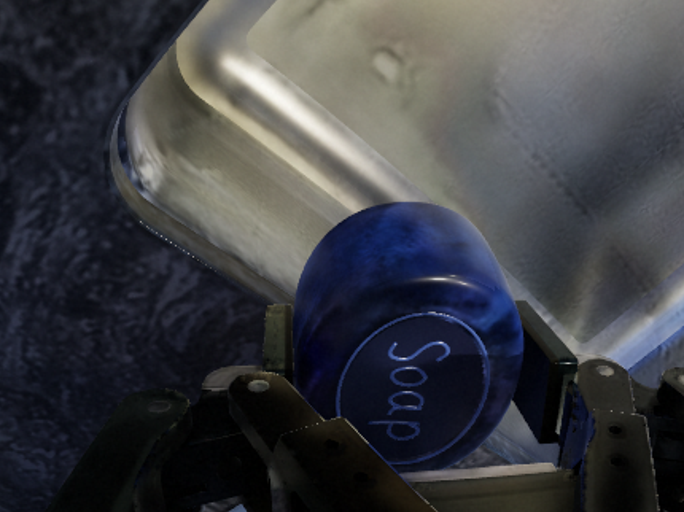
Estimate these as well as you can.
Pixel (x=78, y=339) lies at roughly 21.1 centimetres from the camera.
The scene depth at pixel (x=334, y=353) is 13.4 centimetres.
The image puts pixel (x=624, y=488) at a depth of 8.1 centimetres.
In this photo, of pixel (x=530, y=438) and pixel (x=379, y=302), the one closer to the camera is pixel (x=379, y=302).
